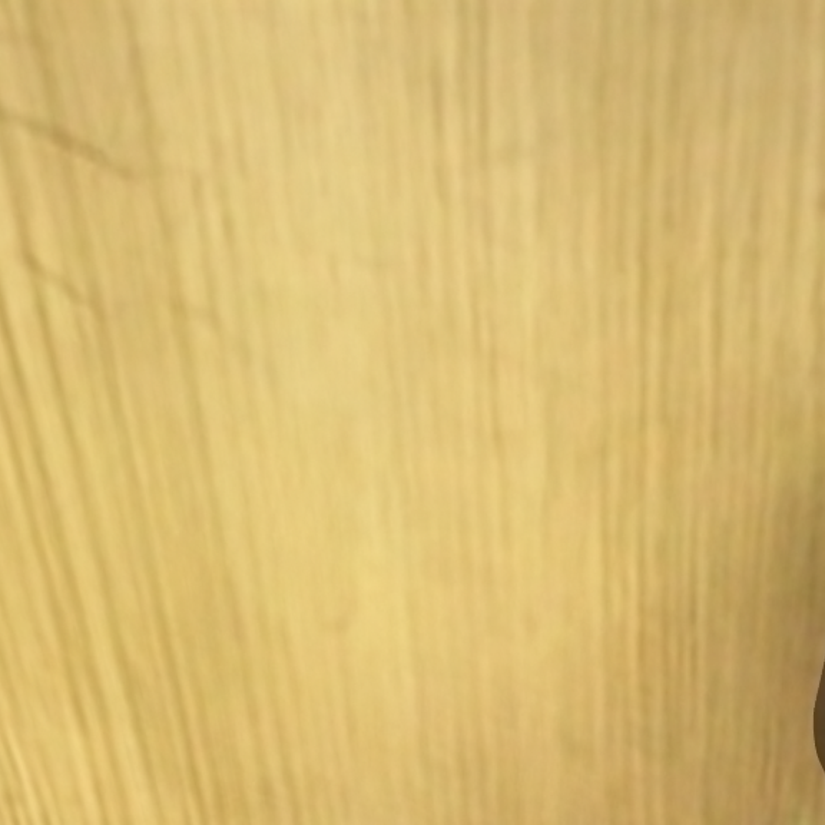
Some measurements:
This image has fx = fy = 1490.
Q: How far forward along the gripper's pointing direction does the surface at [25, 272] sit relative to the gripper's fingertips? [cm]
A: 8.1 centimeters.
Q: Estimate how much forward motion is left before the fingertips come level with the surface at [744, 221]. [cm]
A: 8.0 centimeters.
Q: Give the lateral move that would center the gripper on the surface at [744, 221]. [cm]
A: Right: 5.5 centimeters.
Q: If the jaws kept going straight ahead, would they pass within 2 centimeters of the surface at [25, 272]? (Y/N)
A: N.
